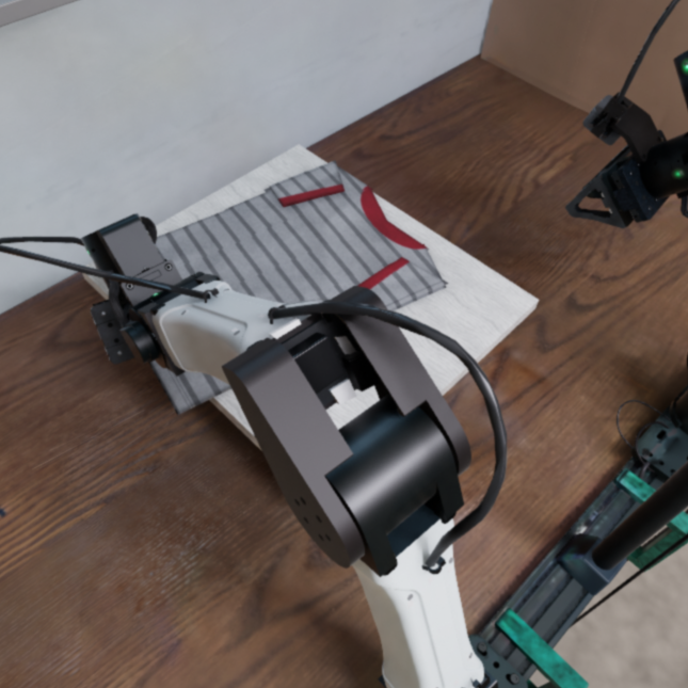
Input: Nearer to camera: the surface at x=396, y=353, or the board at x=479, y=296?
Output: surface at x=396, y=353
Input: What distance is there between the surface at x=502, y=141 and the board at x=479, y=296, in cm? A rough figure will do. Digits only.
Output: 50
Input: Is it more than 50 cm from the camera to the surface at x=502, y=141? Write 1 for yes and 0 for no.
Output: 1
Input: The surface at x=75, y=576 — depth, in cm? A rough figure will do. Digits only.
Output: 67
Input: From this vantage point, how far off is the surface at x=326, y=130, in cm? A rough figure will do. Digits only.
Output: 116
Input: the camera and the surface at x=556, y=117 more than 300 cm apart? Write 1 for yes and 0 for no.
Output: 0
